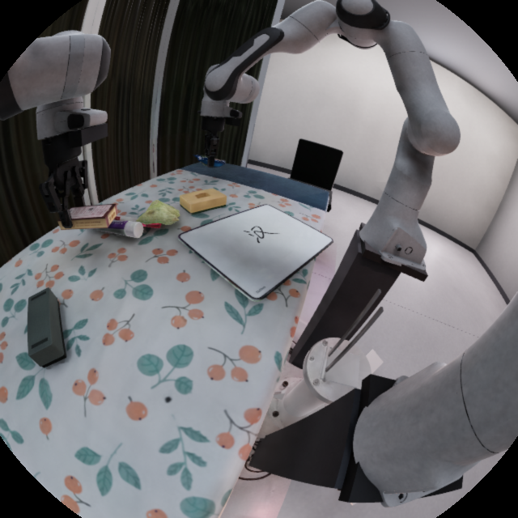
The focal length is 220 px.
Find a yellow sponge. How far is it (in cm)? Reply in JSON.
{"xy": [208, 201], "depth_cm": 52.1}
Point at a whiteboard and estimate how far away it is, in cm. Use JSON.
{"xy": [278, 247], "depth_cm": 45.3}
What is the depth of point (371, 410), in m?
0.182
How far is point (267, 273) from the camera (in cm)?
38.1
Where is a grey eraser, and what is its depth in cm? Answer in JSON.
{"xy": [42, 307], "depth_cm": 18.6}
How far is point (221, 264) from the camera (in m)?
0.381
